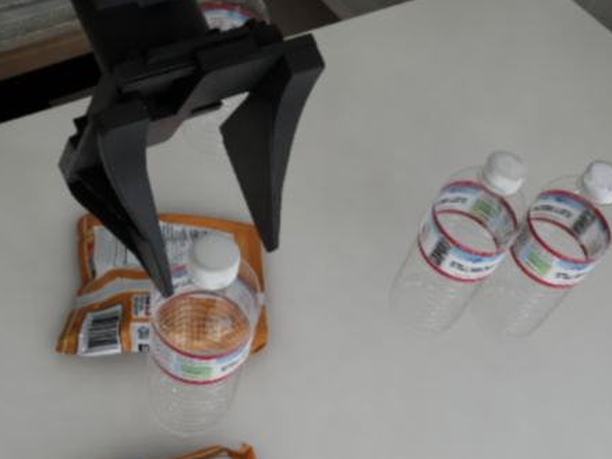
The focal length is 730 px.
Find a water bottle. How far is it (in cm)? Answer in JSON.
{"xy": [187, 336], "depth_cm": 40.6}
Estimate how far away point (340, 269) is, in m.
0.65
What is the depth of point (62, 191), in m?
0.63
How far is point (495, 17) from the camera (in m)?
0.94
